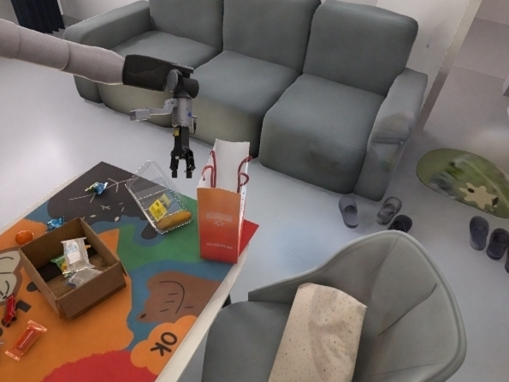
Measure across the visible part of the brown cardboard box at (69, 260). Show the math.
Actual size ≈ 21.5 cm
Opposite edges: (50, 231), (97, 305)
Apparent size = √((97 − 50)² + (305 − 231)²) = 88 px
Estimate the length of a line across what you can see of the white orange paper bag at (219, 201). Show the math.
Actual size ≈ 31.8 cm
Opposite edges: (212, 260), (228, 141)
Apparent size = √((228 − 212)² + (260 − 141)²) = 120 px
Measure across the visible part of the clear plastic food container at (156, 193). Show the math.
Actual size ≈ 11.8 cm
Opposite edges: (141, 209), (176, 186)
Apparent size = √((176 − 141)² + (209 − 186)²) = 42 px
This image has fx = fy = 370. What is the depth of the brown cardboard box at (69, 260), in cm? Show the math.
Distance from the camera = focal length × actual size ÷ apparent size = 370 × 21.5 ÷ 88 = 90.4 cm
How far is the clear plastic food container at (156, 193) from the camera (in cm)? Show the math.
Distance from the camera = focal length × actual size ÷ apparent size = 370 × 11.8 ÷ 42 = 104.0 cm
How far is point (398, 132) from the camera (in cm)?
193.9
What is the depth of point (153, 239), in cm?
103.3
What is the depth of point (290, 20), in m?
2.465
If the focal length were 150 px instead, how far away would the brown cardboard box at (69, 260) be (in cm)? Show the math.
Distance from the camera = focal length × actual size ÷ apparent size = 150 × 21.5 ÷ 88 = 36.6 cm
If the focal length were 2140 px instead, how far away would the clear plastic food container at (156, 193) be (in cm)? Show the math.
Distance from the camera = focal length × actual size ÷ apparent size = 2140 × 11.8 ÷ 42 = 601.2 cm
